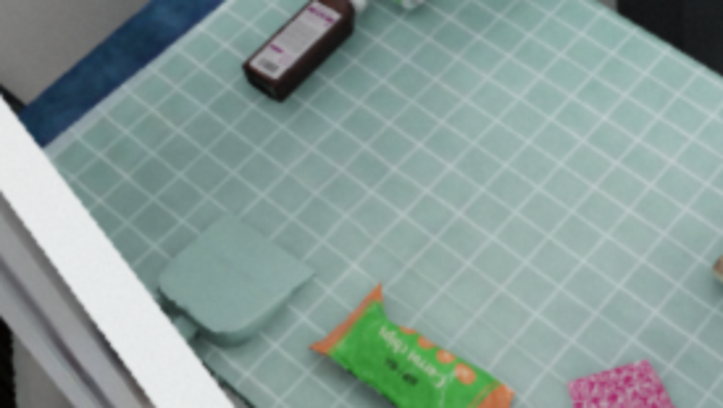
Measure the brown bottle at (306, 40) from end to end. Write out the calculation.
True size ≈ 14.9 cm
Opposite edges: (256, 89), (349, 1)
Size in pixels = √((349 − 256)² + (89 − 1)²) = 128 px
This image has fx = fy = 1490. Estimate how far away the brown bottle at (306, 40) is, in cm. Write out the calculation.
Distance from the camera = focal length × true size ÷ size in pixels = 1490 × 14.9 ÷ 128 = 173.4 cm
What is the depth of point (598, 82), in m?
1.714
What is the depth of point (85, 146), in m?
1.704
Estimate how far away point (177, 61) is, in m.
1.767
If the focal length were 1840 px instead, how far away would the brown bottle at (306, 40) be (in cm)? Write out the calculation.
Distance from the camera = focal length × true size ÷ size in pixels = 1840 × 14.9 ÷ 128 = 214.2 cm
